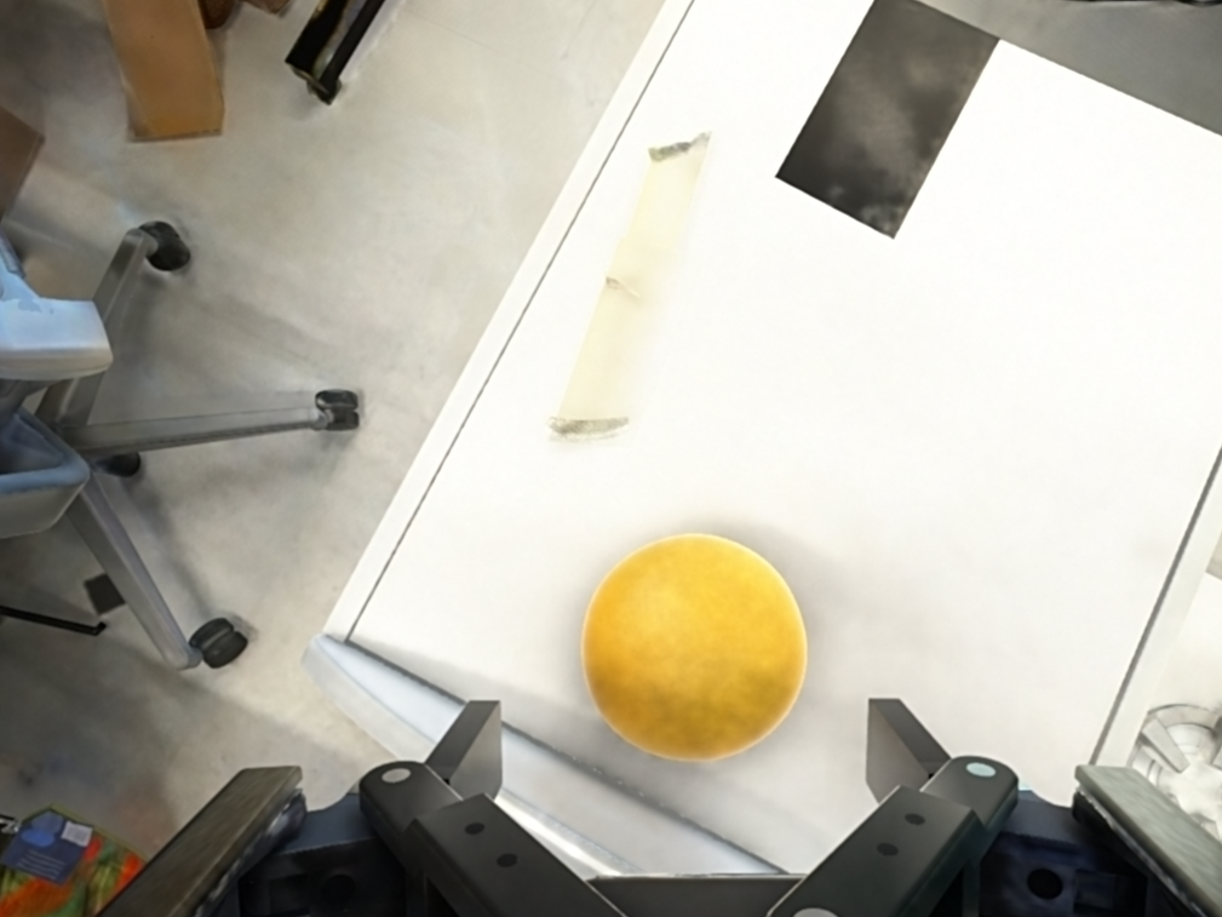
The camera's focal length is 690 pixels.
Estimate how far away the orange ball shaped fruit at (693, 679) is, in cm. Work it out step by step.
Actual size ~ 6.0 cm
Edges: (693, 534), (693, 760)
Size in pixels = 760 - 534 = 226 px
Depth = focal length * actual size / size in pixels = 690 * 6.0 / 226 = 18.3 cm
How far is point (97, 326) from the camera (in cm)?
65.6
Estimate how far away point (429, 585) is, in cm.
23.3
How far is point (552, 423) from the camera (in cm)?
23.8
